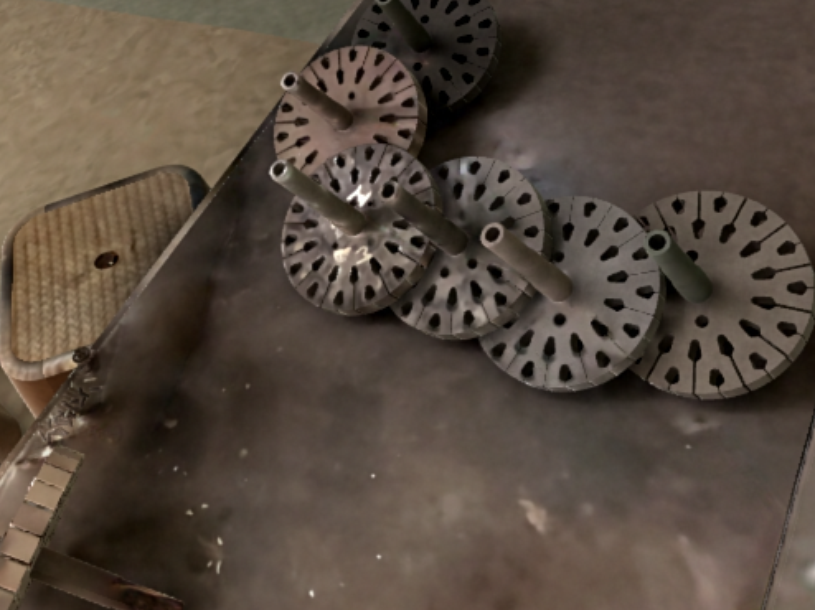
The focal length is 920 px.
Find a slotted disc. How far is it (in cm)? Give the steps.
Position in the image: (734, 294)
Opposite edges: (722, 398), (726, 193)
Apparent size = √((726 - 722)² + (398 - 193)²) = 205 px
Actual size ≈ 12.6 cm
Distance = focal length × actual size / apparent size = 920 × 12.6 / 205 = 56.5 cm
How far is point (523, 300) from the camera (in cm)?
59.0
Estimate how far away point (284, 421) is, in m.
0.613
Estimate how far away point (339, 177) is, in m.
0.686
